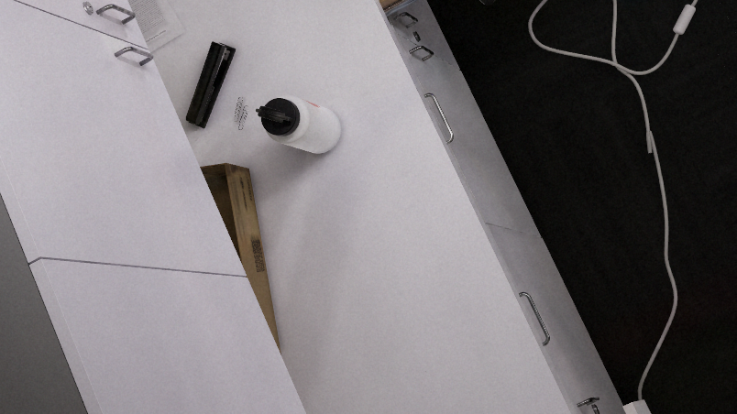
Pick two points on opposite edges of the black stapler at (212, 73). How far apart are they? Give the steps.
Actual span ~ 16.7 cm
Opposite edges: (194, 124), (224, 44)
Apparent span = sqrt((224 - 194)**2 + (124 - 44)**2) = 85 px
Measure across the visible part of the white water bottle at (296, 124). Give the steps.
Actual span ~ 8.5 cm
Opposite edges: (290, 145), (305, 100)
Apparent span = sqrt((305 - 290)**2 + (145 - 100)**2) = 47 px
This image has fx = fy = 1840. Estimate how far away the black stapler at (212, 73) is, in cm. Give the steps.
Depth = focal length * actual span / apparent span = 1840 * 16.7 / 85 = 361.5 cm
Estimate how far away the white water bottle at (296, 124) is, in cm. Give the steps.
Depth = focal length * actual span / apparent span = 1840 * 8.5 / 47 = 332.8 cm
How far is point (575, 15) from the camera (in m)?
4.27
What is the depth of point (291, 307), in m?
3.50
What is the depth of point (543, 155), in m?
4.25
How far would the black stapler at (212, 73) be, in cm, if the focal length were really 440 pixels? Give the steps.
Depth = focal length * actual span / apparent span = 440 * 16.7 / 85 = 86.4 cm
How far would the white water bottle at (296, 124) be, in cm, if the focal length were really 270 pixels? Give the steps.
Depth = focal length * actual span / apparent span = 270 * 8.5 / 47 = 48.8 cm
